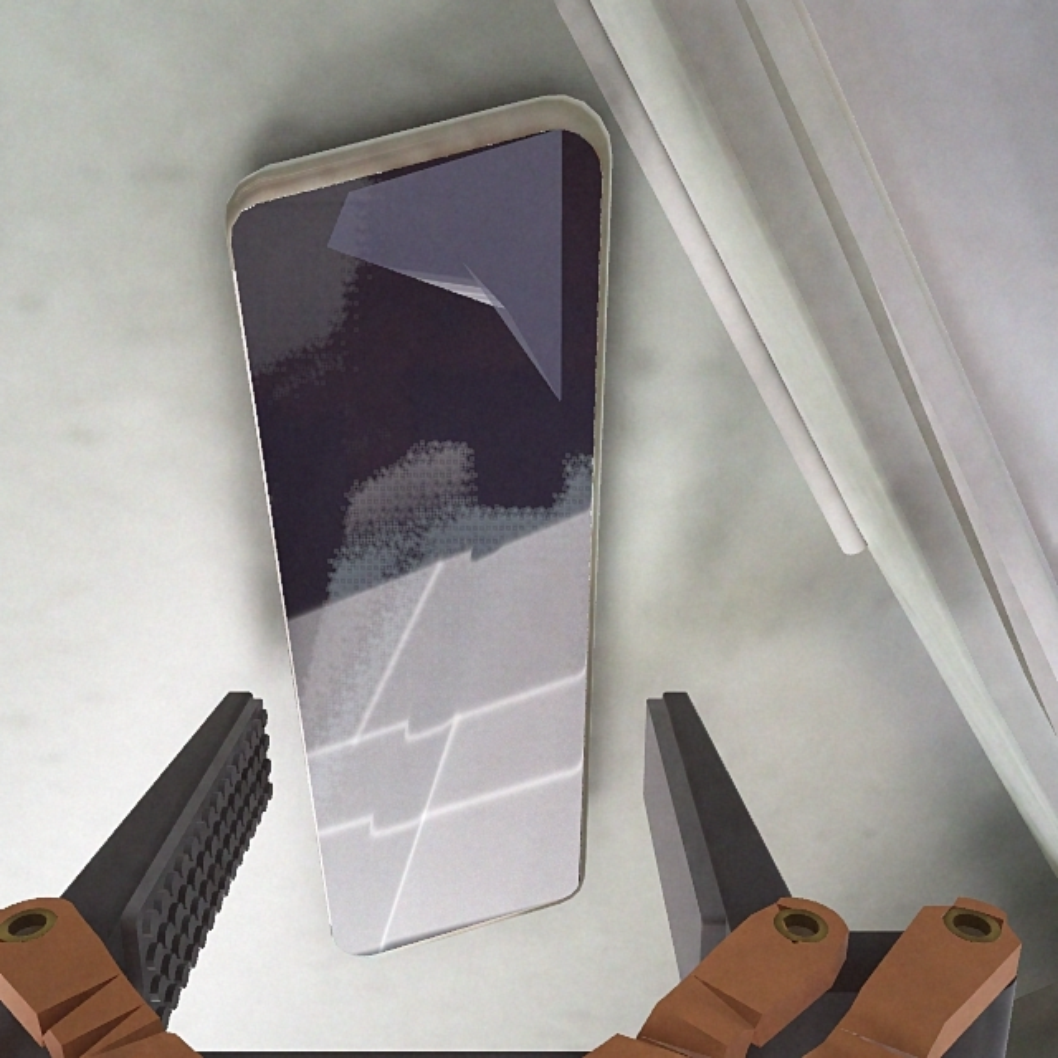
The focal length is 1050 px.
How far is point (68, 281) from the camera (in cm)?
15.9
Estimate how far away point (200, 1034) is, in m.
0.256
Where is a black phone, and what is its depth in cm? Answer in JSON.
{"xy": [374, 364], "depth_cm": 15.8}
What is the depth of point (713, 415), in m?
0.182
